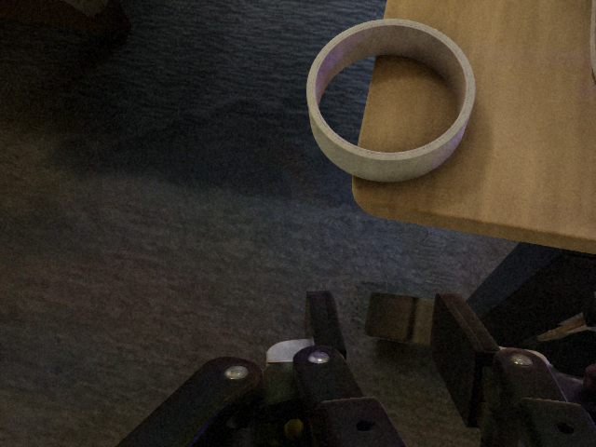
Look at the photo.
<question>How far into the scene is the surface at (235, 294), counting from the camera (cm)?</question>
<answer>~105.5 centimeters</answer>
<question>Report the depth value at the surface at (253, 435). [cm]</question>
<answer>~11.5 centimeters</answer>
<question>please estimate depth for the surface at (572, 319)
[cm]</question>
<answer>~98.5 centimeters</answer>
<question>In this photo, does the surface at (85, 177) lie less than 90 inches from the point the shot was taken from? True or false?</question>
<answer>true</answer>
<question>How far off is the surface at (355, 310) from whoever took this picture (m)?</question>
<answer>~1.024 meters</answer>
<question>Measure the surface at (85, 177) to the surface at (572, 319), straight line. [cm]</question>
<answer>~100.7 centimeters</answer>
